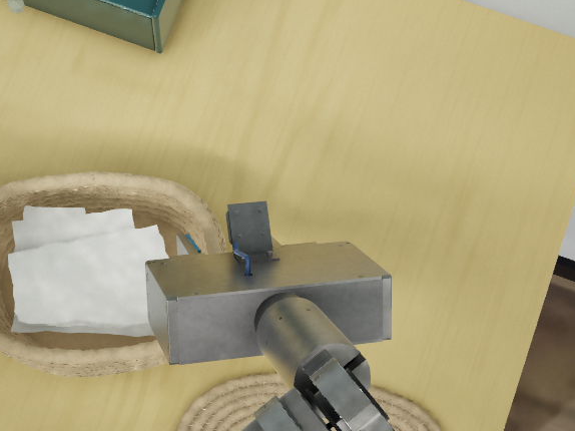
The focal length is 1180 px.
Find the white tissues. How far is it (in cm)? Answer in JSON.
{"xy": [63, 268], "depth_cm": 92.1}
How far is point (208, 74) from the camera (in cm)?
102.0
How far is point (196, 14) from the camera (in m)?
1.032
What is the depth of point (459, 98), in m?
1.014
